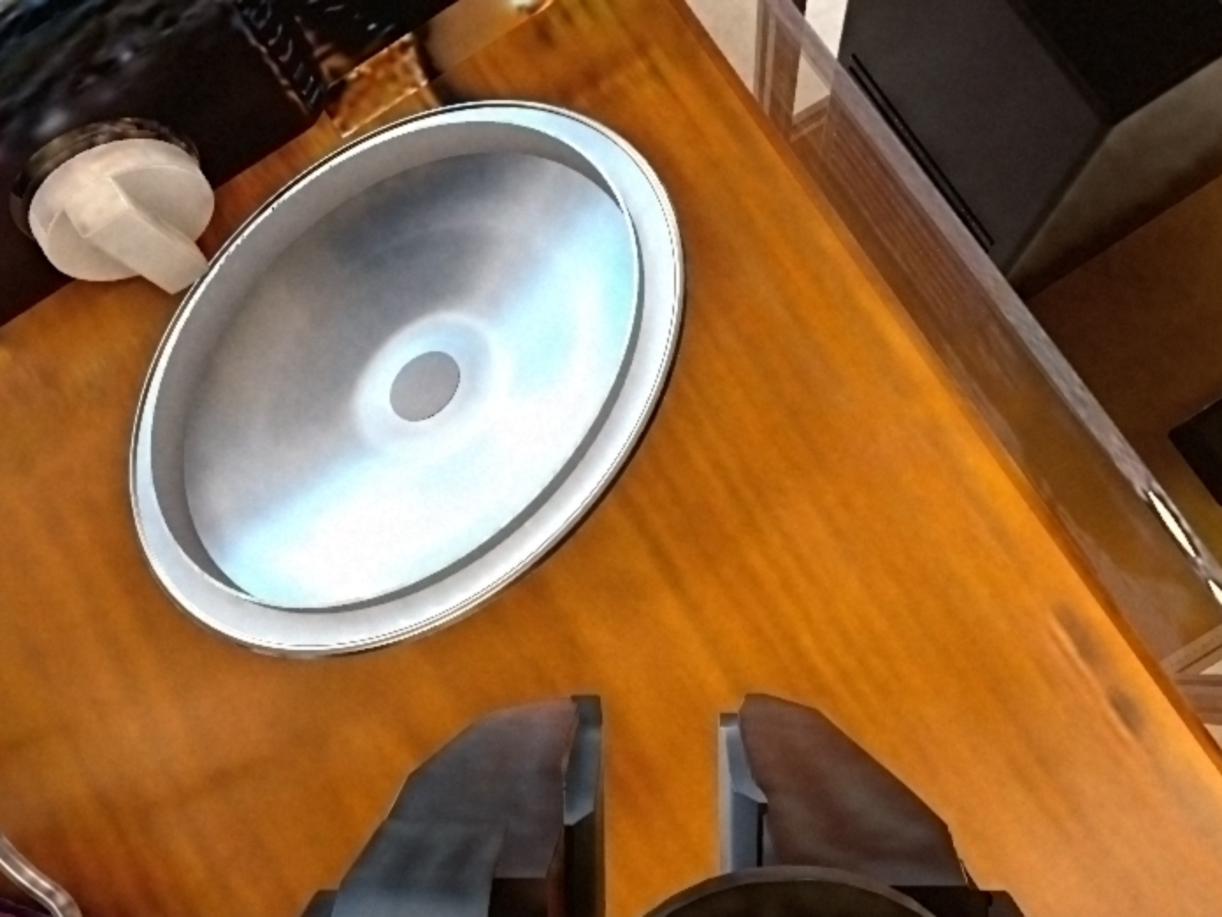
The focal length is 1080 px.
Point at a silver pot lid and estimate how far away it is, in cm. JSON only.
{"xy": [467, 422], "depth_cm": 17.0}
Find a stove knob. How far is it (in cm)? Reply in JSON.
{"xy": [116, 188], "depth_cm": 16.5}
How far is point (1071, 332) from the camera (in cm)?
70.8
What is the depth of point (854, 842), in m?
0.081
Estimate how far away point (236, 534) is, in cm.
17.0
